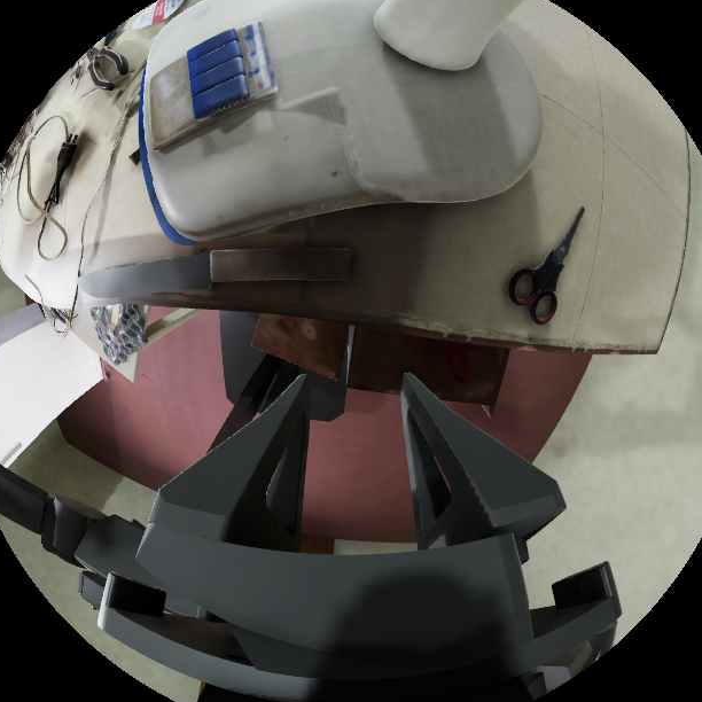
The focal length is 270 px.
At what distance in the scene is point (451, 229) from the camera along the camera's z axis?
0.204 m

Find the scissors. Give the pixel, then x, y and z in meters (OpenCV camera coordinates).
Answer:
[550,267], at (0.187, -0.077, 0.202)

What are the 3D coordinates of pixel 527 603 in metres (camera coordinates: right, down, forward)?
(0.028, 0.041, 0.024)

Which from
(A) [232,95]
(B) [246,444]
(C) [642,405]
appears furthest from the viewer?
(C) [642,405]

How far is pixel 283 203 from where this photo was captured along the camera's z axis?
15.0 cm

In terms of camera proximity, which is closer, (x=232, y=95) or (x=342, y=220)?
(x=232, y=95)

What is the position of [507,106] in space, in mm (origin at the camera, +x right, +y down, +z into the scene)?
(109, -170, 113)

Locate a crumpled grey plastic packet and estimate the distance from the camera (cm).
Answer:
[126, 321], 52.7 cm

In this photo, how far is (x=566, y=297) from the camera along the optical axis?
0.734ft

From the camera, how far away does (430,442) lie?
7.3 cm

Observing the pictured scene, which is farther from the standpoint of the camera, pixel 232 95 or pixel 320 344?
pixel 320 344

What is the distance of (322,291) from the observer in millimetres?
226

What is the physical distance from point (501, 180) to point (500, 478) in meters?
0.185

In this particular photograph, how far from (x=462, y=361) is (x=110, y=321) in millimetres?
830

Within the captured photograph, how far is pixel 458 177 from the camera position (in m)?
0.140

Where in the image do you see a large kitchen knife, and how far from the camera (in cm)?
[199, 270], 20.7 cm

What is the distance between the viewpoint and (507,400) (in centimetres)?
159.9

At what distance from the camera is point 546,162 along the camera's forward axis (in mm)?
170

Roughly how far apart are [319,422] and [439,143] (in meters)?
1.641

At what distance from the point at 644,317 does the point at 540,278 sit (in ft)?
0.808
